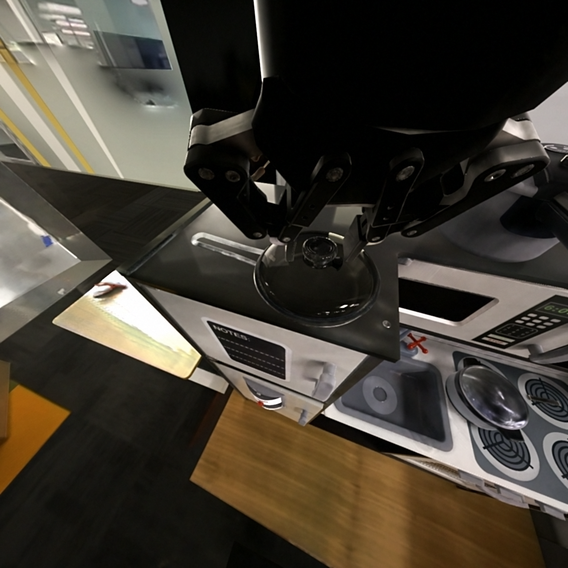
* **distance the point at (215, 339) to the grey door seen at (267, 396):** 23 centimetres.
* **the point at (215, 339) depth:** 32 centimetres.
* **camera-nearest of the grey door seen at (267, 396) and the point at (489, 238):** The point at (489, 238).
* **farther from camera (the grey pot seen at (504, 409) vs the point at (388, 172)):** The grey pot seen at (504, 409).
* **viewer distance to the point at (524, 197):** 18 centimetres.
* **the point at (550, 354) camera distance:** 26 centimetres.
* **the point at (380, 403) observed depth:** 51 centimetres.
